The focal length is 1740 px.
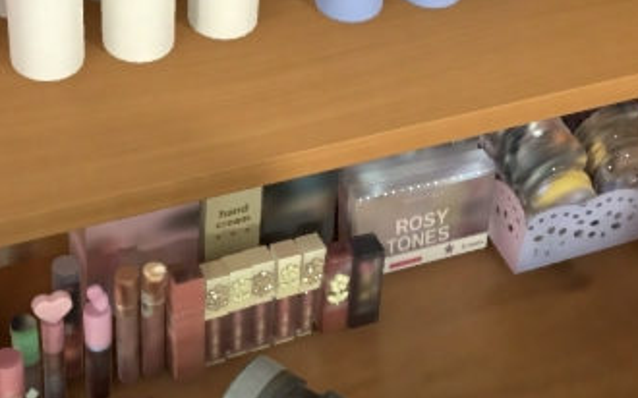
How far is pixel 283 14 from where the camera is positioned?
106.4 cm

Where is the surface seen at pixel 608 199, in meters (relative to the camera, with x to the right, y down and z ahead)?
(0.238, 0.001, 1.419)

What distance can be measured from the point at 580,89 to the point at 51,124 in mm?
312

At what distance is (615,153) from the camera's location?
4.685 ft

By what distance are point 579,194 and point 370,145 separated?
42.9cm

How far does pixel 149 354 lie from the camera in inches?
50.55

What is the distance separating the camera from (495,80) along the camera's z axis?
103.2 cm

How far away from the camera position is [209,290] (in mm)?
1258

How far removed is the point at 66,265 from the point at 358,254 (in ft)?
0.723

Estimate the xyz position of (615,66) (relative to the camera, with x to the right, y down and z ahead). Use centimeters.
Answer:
(18.0, -8.1, 105.1)

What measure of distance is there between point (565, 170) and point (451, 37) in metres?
0.349

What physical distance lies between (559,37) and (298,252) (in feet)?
0.983

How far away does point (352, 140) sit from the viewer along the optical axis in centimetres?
98.4

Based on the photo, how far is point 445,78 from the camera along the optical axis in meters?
1.030

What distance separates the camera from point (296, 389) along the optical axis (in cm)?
95.7

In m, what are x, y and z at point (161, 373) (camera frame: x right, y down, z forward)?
(-0.118, 0.131, 1.303)

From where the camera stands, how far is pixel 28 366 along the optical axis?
1225 millimetres
